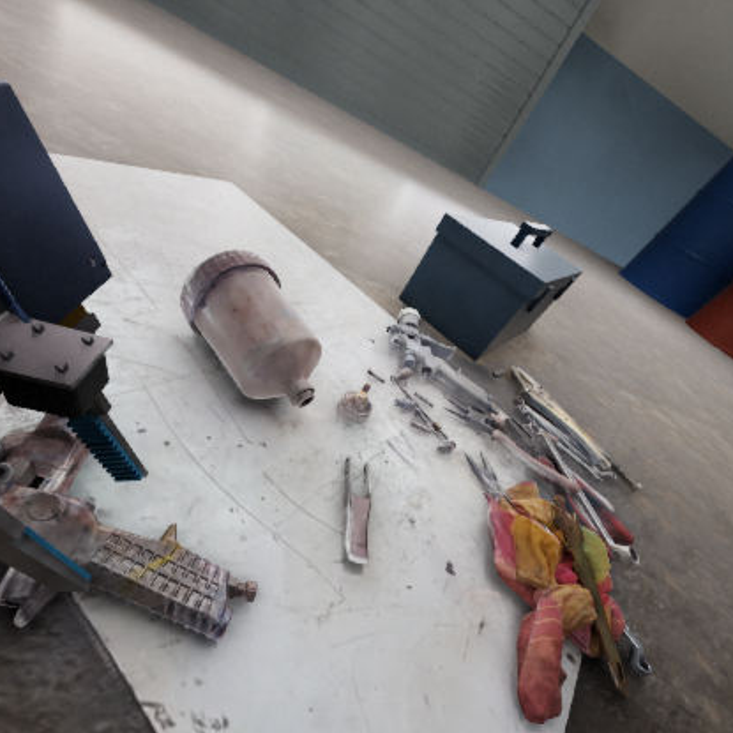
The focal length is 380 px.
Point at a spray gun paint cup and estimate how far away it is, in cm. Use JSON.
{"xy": [271, 324], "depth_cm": 31.3}
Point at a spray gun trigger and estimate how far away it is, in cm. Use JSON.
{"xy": [359, 523], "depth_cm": 30.5}
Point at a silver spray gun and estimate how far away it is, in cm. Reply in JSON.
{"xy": [408, 340], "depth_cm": 53.2}
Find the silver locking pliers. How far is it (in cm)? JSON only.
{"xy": [520, 377], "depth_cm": 64.2}
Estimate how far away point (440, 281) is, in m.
0.64
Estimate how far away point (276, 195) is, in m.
0.81
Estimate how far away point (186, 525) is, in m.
0.26
